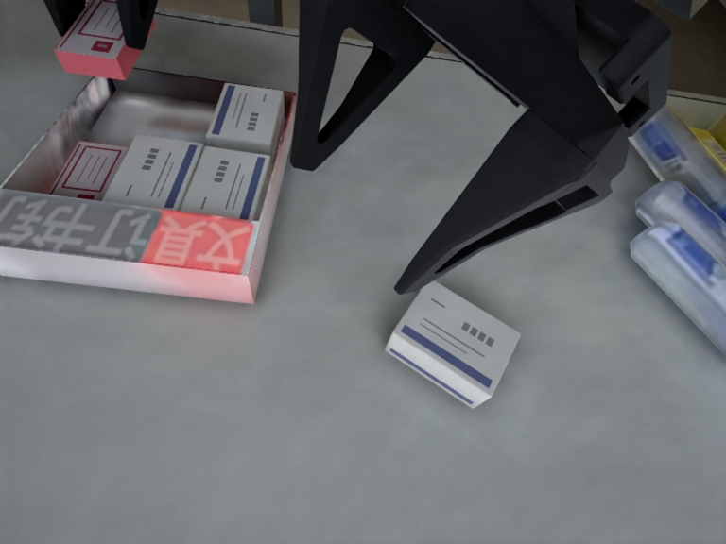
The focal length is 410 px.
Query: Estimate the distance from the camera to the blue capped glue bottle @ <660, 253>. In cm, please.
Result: The blue capped glue bottle @ <660, 253> sits about 24.9 cm away.
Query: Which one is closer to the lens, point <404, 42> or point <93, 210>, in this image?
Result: Point <404, 42> sits closer.
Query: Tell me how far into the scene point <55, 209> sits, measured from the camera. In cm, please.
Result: Around 20.2 cm.
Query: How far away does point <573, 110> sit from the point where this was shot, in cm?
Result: 9.5 cm.
